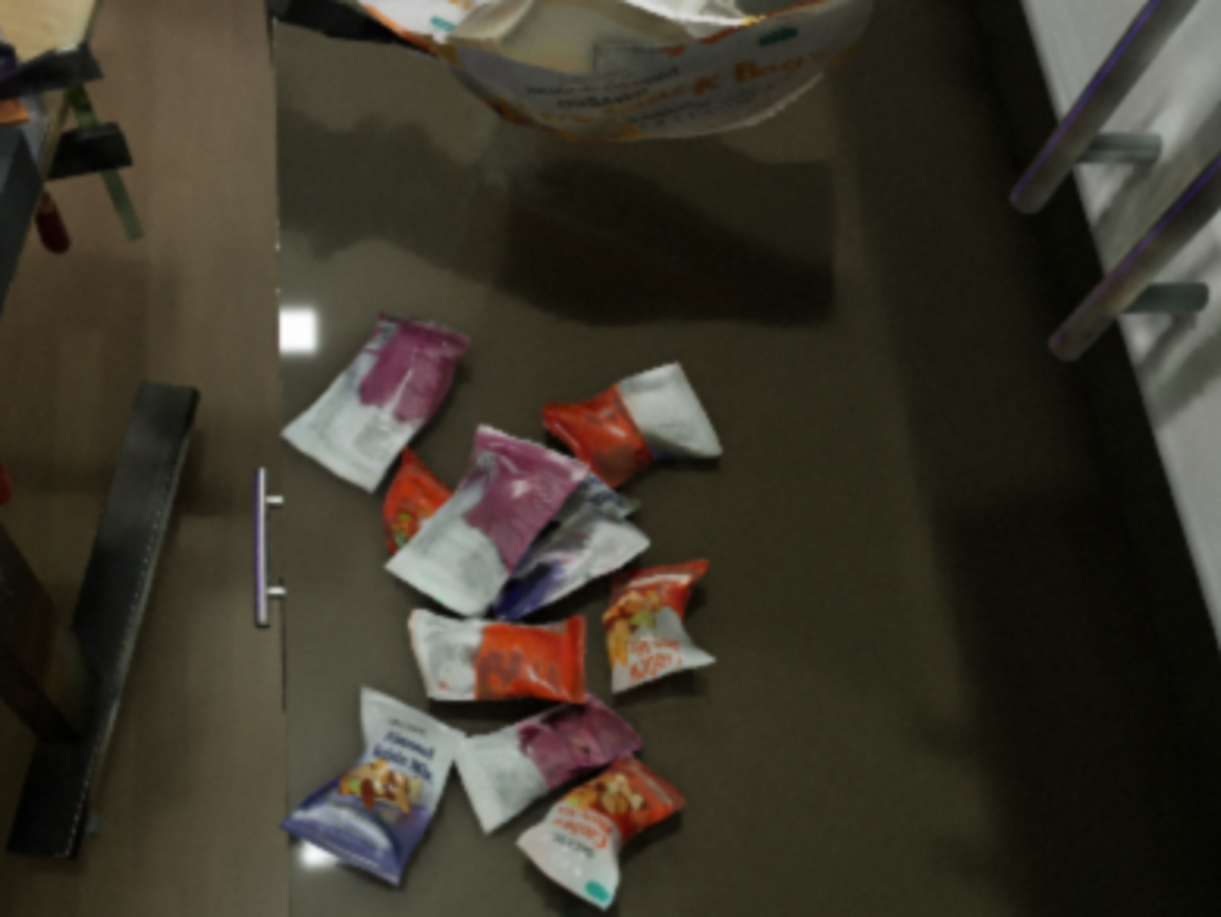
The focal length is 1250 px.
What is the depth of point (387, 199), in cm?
93.7
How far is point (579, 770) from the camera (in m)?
0.768
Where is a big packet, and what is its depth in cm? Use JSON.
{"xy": [500, 42], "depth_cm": 90.3}
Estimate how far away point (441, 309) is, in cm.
90.6
